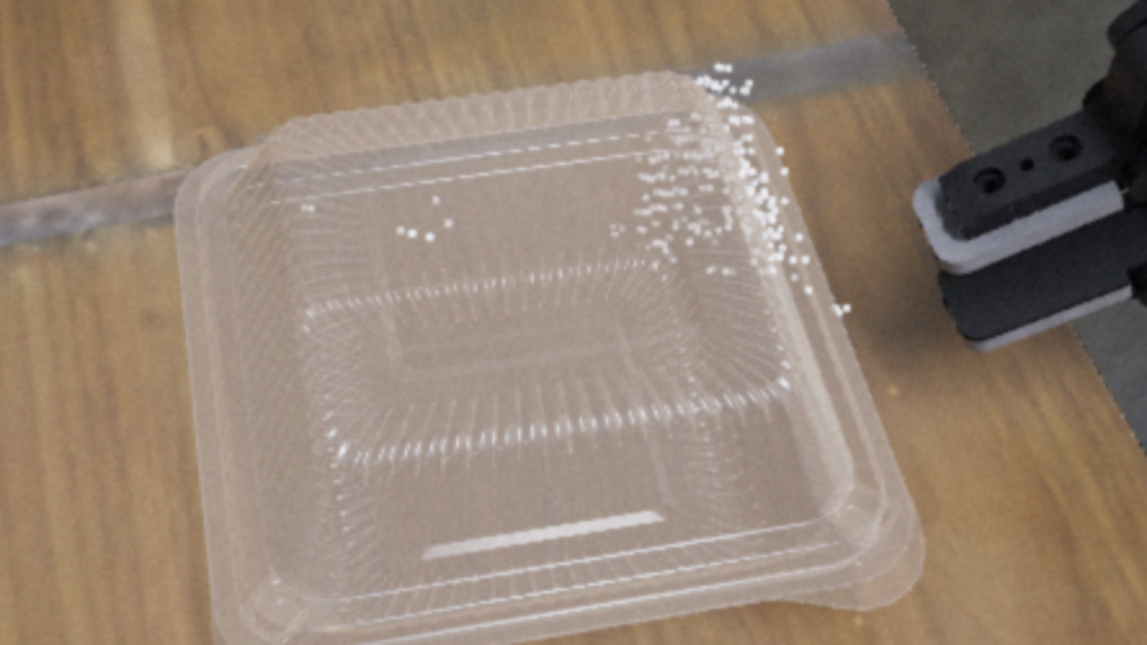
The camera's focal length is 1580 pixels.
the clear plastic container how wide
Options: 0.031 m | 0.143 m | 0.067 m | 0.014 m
0.143 m
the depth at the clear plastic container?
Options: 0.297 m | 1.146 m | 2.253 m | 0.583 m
0.297 m
